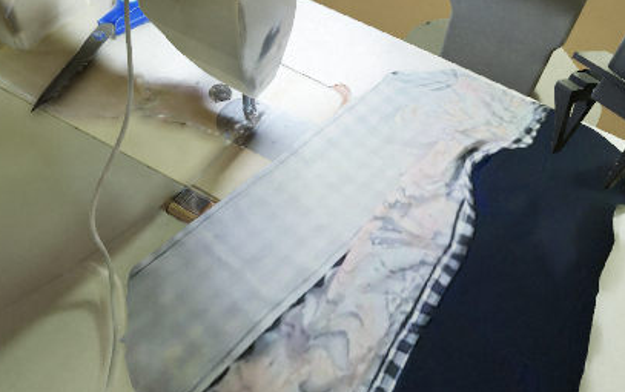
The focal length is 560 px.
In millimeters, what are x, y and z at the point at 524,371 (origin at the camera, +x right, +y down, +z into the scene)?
(175, 144, 447)

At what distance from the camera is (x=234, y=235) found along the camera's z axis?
51.0cm

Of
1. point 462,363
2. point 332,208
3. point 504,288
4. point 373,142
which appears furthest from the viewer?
point 373,142

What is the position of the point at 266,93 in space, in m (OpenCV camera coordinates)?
(-0.048, -0.111, 0.609)

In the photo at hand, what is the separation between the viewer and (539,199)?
0.540 m

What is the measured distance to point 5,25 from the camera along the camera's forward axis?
606 mm

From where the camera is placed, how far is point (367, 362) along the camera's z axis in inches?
17.72

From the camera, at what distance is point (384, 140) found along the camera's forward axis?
574 millimetres

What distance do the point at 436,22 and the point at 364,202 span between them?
89.9 centimetres

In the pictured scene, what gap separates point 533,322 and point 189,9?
380 mm

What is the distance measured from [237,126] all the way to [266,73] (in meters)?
0.097

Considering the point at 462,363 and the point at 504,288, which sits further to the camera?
the point at 504,288

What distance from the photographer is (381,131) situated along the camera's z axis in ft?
1.906

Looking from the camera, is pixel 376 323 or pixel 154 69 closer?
pixel 376 323

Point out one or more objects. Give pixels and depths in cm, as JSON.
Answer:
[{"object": "blue handled scissors", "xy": [86, 49], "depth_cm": 62.1}]

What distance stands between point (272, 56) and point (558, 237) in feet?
1.038

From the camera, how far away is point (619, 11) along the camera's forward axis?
1953 millimetres

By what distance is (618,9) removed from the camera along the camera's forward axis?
1958 millimetres
